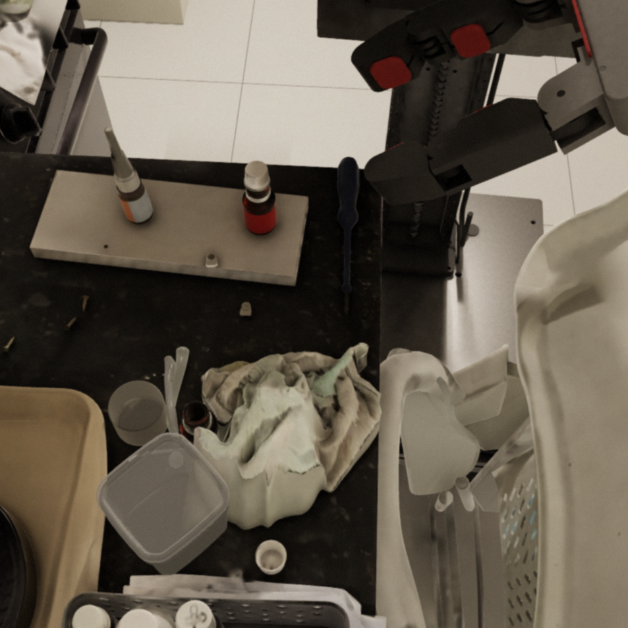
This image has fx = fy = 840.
Input: depth from camera for point (459,522)
Output: Approximately 1755 millimetres
Input: Please compute the straight-line distance between the light grey board at (70,211) and the blue screwdriver at (348,177).
Output: Approximately 282 millimetres
Input: Let me know the depth of the light grey board at (70,211).
Output: Approximately 842 millimetres
